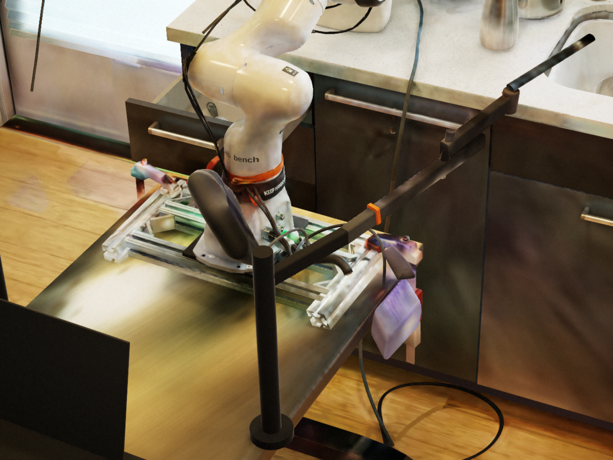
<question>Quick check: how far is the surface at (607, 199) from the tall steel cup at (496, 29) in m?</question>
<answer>0.44</answer>
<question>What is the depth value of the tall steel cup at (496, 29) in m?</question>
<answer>3.25</answer>
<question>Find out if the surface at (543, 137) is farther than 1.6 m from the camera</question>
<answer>Yes</answer>
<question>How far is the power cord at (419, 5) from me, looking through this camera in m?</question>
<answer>3.43</answer>
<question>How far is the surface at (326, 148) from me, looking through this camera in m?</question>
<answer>3.42</answer>
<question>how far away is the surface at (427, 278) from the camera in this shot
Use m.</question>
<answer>3.51</answer>
